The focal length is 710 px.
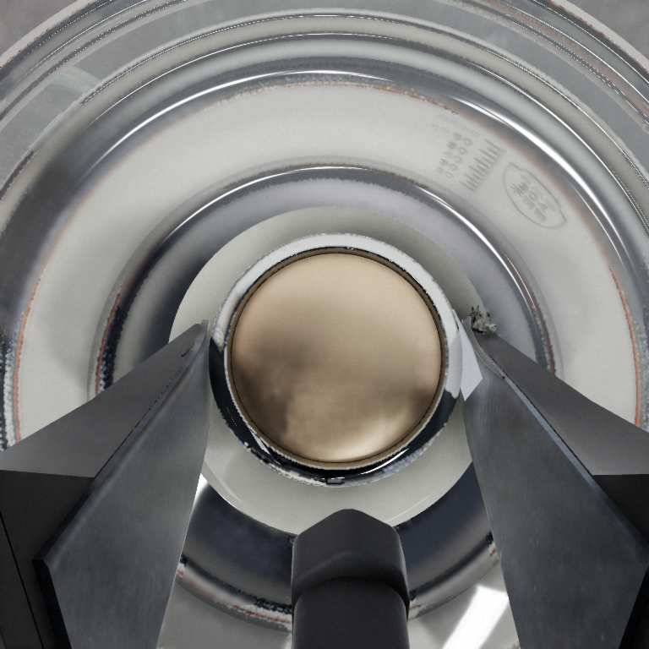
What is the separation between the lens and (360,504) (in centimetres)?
14.3

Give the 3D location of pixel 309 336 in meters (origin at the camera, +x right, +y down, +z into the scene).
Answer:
(-0.002, 0.002, 0.120)

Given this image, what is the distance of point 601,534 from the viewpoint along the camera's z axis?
7.7cm

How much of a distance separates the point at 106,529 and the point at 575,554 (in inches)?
2.18

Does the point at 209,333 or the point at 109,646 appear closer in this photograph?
the point at 109,646

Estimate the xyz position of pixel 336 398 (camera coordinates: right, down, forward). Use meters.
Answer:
(0.002, 0.012, 0.118)

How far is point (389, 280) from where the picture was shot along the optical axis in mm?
123

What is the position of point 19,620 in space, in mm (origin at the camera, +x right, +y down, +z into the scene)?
(-29, 28, 66)

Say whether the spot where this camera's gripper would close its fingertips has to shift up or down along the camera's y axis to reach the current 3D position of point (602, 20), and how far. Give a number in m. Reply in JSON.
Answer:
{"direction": "up", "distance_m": 0.163}

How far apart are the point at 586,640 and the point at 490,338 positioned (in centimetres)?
5.3

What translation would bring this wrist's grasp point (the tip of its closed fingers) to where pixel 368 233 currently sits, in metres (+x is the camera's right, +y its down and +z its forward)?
(0.007, -0.023, 0.014)

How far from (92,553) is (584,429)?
2.44 inches

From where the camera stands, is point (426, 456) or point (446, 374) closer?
point (446, 374)

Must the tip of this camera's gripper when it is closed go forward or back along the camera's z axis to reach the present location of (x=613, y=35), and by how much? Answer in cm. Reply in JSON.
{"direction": "forward", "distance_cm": 4.8}

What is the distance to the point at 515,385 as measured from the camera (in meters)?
0.10

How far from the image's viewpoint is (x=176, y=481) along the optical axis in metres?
0.11

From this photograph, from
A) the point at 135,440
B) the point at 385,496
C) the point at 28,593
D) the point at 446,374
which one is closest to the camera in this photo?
the point at 28,593

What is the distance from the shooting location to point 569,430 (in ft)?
0.30

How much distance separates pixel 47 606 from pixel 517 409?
65 millimetres

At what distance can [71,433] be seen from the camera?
0.298ft

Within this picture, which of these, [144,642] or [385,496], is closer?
[144,642]

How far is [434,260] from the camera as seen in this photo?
151 mm

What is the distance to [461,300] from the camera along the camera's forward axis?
0.15 m

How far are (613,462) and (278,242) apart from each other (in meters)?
0.09

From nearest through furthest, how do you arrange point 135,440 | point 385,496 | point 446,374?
point 135,440 → point 446,374 → point 385,496

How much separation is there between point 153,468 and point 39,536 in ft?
0.09

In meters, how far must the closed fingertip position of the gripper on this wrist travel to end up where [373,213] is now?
0.03
